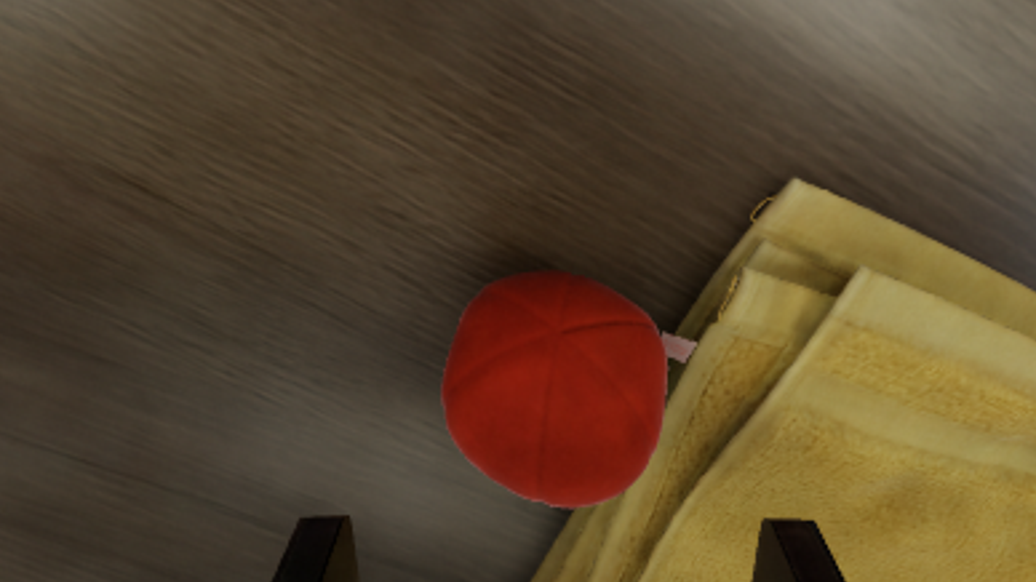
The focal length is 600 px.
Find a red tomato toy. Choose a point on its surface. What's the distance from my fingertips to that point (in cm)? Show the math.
Where the fingertips would meet: at (554, 524), depth ~ 10.4 cm
Red tomato toy: at (559, 356), depth ~ 11.8 cm
Ahead = object depth - fingertip depth = 11.8 - 10.4 = 1.4 cm
Right of the fingertips ~ 0.1 cm
Down from the fingertips ~ -2.6 cm
Distance = sqrt(ahead**2 + right**2 + down**2) = sqrt(1.4**2 + 0.1**2 + (-2.6)**2) = 3.0 cm
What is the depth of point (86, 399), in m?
0.169
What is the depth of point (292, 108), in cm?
14.3
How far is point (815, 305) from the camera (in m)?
0.148
